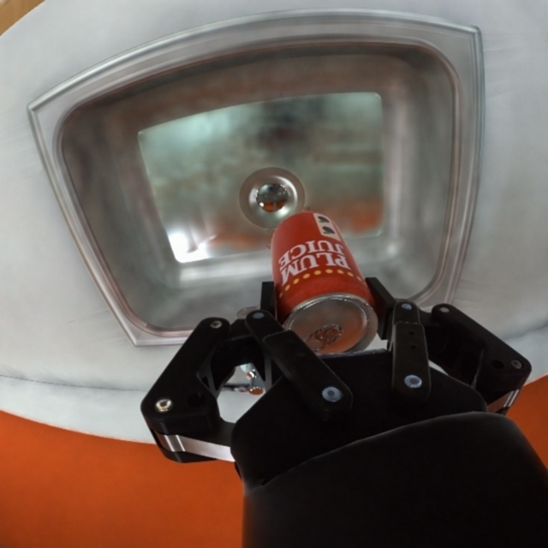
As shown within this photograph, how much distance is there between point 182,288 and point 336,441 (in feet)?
1.354

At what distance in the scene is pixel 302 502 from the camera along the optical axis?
36 mm

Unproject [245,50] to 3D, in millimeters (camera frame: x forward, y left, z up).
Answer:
(188, 24, 189)

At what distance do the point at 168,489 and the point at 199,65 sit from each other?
0.534 metres

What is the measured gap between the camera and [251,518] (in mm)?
42

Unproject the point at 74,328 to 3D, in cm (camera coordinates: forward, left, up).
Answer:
(37.6, 32.4, -8.8)

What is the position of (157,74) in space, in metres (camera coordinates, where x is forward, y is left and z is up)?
(0.197, 0.104, 0.179)

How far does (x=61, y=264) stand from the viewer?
0.306 meters

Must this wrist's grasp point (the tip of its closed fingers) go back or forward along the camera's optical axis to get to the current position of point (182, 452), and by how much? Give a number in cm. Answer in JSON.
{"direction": "back", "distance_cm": 9.7}

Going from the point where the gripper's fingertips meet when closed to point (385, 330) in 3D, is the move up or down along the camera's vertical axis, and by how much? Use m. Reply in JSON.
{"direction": "down", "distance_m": 0.018}

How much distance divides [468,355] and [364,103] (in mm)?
326

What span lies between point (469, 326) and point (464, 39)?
276 mm

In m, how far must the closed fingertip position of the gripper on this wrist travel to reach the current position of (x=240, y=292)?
0.262

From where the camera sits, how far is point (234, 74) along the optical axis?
269mm

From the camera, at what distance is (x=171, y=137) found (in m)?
0.328

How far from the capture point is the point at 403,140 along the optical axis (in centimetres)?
32.1

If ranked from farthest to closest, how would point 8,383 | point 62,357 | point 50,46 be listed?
point 8,383, point 62,357, point 50,46

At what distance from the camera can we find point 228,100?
11.95 inches

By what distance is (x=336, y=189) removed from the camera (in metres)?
0.375

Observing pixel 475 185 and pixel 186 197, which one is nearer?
pixel 475 185

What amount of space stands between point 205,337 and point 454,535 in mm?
102

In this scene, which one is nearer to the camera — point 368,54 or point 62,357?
point 368,54

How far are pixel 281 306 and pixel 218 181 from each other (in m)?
0.277

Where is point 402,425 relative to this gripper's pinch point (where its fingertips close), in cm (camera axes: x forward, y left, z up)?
(-10.7, -0.8, -3.2)

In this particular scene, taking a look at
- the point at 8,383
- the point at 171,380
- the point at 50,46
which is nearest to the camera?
the point at 171,380

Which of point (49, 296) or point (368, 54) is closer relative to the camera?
point (368, 54)

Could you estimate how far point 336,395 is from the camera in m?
0.072
